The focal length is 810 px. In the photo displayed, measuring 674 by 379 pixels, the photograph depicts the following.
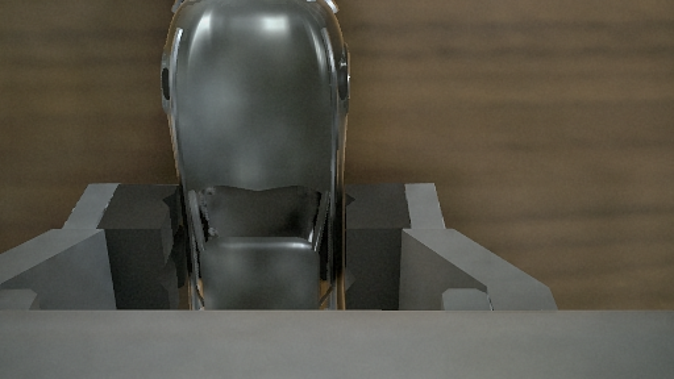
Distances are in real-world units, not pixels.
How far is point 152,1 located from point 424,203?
5.6 centimetres

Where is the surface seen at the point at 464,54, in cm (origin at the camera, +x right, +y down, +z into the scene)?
(2.2, -2.3, 13.9)

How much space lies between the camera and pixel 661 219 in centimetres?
15.4

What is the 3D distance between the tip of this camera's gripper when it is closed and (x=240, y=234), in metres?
0.01

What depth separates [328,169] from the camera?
0.405 feet

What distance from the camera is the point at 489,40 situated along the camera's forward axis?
0.14m

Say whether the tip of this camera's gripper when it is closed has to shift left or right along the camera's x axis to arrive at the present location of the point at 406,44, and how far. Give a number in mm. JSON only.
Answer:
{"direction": "right", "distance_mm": 24}

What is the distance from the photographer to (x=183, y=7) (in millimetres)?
115

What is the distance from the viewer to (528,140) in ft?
0.48

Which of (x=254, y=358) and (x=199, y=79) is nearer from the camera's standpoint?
(x=254, y=358)

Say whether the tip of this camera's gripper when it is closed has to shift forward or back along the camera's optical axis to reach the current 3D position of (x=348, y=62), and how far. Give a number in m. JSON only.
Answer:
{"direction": "back", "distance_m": 0.019}

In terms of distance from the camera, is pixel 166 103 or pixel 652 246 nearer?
pixel 166 103

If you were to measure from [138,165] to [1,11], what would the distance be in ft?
0.11

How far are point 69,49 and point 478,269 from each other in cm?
8.0

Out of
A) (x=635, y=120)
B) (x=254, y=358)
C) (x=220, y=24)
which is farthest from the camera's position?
(x=635, y=120)

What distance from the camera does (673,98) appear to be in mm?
143

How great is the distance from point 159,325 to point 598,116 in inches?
3.68

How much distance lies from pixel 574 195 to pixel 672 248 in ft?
0.08

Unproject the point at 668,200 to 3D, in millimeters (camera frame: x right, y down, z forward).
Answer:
(62, 2, 152)

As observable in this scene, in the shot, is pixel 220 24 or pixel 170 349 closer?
pixel 170 349

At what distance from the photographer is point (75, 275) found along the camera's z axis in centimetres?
11.4

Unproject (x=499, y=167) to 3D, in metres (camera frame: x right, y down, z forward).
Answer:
(0.030, -0.004, 0.149)

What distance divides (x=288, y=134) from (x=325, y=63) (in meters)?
0.01

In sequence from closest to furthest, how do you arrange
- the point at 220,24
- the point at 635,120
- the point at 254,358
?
1. the point at 254,358
2. the point at 220,24
3. the point at 635,120

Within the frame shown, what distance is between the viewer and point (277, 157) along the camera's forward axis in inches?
4.79

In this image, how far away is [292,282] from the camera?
126mm

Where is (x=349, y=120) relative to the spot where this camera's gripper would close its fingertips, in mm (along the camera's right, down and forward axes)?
(14, -17, 6)
